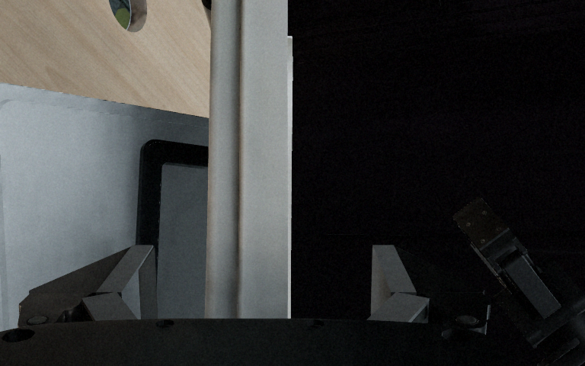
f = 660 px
Is the spot at x=226, y=134 beyond where the jaws end up after a 0.7 inches advance along their pointing direction?
Answer:
Yes.
With depth held fixed, what translation aligns the gripper with the spot at x=151, y=30?
Answer:
About 4.1 inches to the left and 3.0 inches up.
The spot at x=226, y=134 — how much sideways and how much up or down to line up?
Answer:
The offset is 0.5 inches to the left and 1.6 inches up.
how far to strafe and how far to raise or lower to aim at the spot at x=31, y=89
Answer:
Translate 3.3 inches to the left and 2.1 inches up.
Guess how far the spot at x=151, y=30 is from the lens.
Answer:
It's roughly 20.7 inches from the lens.
Along the approach axis only, how far from the fingertips to the spot at x=31, y=89?
Answer:
Close to 1.8 inches.
